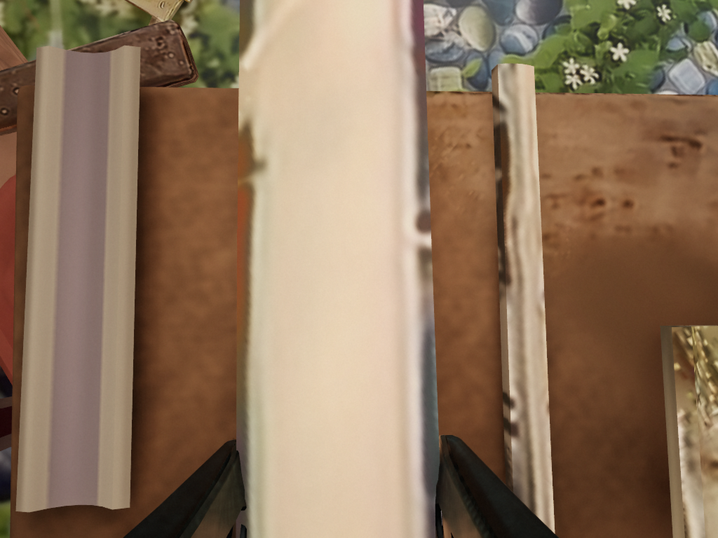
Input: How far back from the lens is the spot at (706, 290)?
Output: 5.9 in
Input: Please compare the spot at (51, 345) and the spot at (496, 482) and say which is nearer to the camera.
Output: the spot at (496, 482)
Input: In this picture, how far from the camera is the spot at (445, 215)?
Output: 5.8 in
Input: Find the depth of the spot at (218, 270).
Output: 5.6 in
